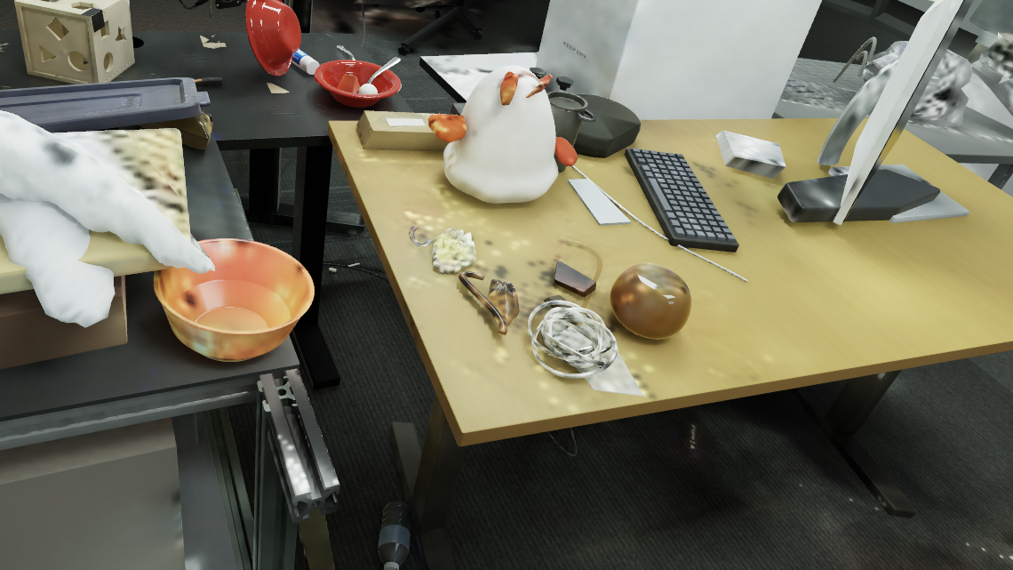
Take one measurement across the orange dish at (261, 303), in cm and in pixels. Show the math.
Actual size ≈ 16.6 cm
Edge pixels: (177, 336), (291, 256)
Size in pixels = √((291 − 177)² + (336 − 256)²) = 139 px
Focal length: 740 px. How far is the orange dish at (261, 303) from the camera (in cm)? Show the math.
Distance = focal length × actual size ÷ size in pixels = 740 × 16.6 ÷ 139 = 88.4 cm
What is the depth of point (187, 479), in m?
1.209
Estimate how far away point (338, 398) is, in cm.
184.5
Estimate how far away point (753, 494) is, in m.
1.840
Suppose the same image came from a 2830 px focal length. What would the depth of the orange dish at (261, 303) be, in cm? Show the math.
Distance = focal length × actual size ÷ size in pixels = 2830 × 16.6 ÷ 139 = 338.0 cm
